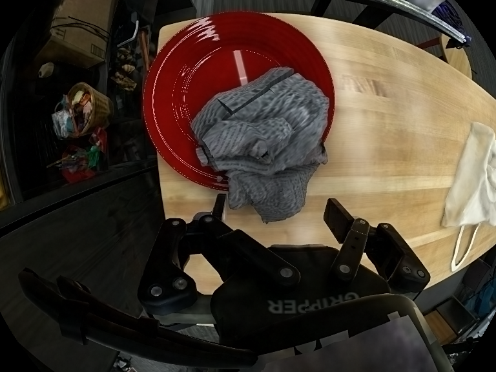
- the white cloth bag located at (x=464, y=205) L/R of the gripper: Right.
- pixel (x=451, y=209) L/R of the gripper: Right.
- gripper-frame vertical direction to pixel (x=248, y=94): Up.
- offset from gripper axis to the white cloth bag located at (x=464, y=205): Right 44.2 cm, down 4.9 cm.
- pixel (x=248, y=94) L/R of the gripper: Left.
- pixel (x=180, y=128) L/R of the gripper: Left.
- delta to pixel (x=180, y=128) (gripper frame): Left 11.6 cm, up 5.4 cm, forward 10.7 cm.
